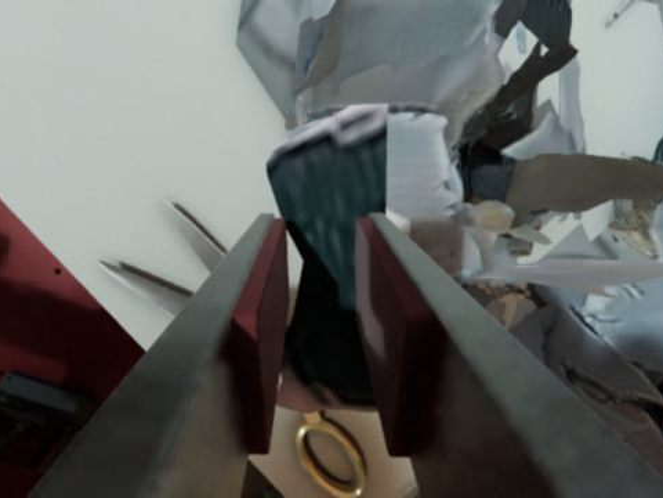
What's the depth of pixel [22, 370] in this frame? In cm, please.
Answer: 55.5cm
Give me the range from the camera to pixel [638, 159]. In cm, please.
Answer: 27.0cm
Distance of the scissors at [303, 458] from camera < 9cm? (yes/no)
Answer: no
